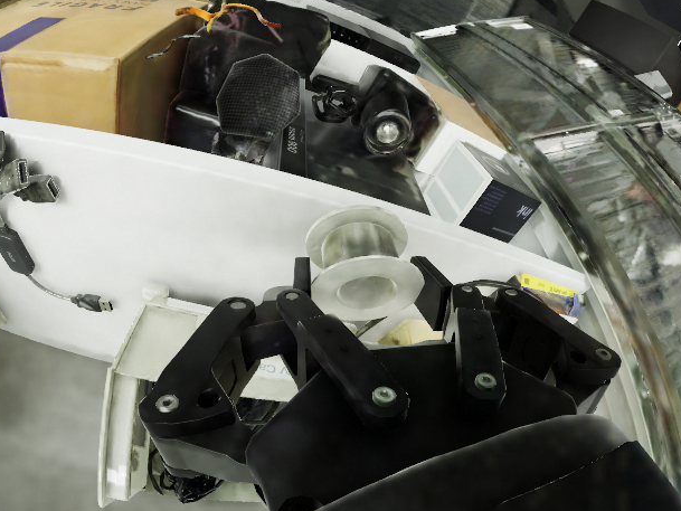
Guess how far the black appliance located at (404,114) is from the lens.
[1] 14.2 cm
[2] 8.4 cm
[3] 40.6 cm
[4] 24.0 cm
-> [3]
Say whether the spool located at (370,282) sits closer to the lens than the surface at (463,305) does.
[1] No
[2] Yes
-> [1]
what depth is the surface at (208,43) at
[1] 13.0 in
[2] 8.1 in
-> [1]
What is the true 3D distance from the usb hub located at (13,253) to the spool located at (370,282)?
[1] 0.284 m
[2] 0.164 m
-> [1]
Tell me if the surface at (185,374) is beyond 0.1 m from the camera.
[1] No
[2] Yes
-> [1]
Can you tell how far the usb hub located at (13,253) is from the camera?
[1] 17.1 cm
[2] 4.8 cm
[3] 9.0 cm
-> [1]
